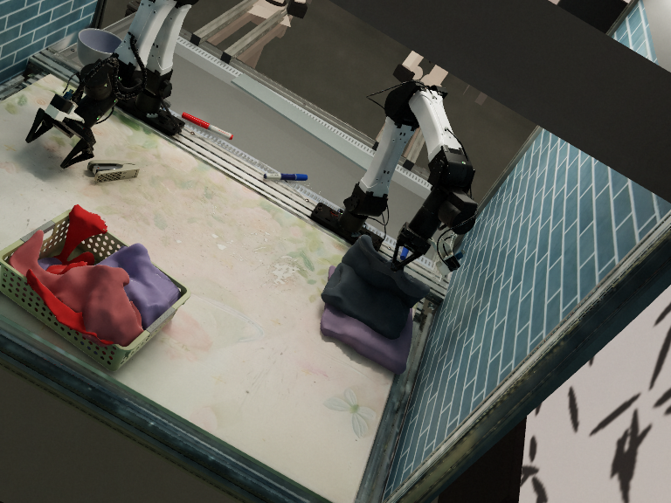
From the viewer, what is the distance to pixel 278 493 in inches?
49.43

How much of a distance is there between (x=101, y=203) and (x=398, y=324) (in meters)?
0.71

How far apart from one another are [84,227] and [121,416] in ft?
1.25

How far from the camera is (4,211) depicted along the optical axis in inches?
56.00

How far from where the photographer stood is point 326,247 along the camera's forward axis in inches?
70.25

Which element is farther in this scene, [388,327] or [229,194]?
[229,194]

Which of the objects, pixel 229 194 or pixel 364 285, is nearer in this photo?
pixel 364 285

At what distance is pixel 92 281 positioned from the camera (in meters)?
1.26

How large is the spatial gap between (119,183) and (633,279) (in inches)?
46.30

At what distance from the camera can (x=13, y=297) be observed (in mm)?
1275

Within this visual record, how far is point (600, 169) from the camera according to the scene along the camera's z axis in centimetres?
120.7

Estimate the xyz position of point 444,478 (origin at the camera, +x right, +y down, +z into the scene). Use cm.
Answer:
(17.0, 35.4, 110.4)

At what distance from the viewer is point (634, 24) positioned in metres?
1.52

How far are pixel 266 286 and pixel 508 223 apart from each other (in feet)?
1.87

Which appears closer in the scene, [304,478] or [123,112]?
[304,478]

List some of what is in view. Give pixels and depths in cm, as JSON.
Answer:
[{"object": "green plastic basket", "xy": [54, 249], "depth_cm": 139.8}]

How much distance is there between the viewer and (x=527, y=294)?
1.22 m

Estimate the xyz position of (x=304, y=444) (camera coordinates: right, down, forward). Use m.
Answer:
(-0.059, 0.364, 1.338)
